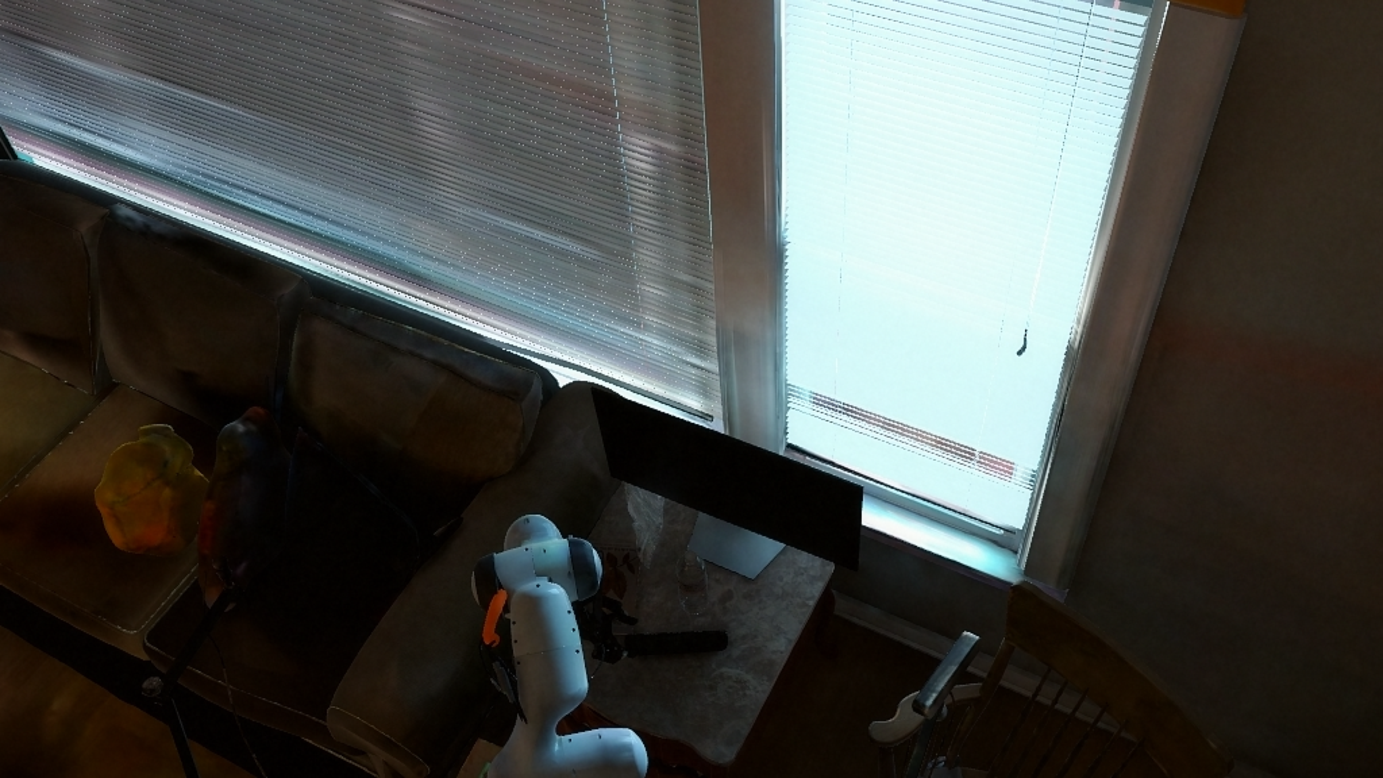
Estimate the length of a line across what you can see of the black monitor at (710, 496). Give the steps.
Real span ≈ 60.8 cm
Opposite edges: (606, 458), (860, 551)
Span in the image = √((860 - 606)² + (551 - 458)²) = 270 px
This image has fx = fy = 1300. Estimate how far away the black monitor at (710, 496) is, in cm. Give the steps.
Depth = focal length · real span / span in the image = 1300 · 60.8 / 270 = 292.7 cm
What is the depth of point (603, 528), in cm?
303.6
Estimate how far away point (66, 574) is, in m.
3.188
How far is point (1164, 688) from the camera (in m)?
2.372
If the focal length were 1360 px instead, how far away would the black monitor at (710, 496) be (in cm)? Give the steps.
Depth = focal length · real span / span in the image = 1360 · 60.8 / 270 = 306.3 cm
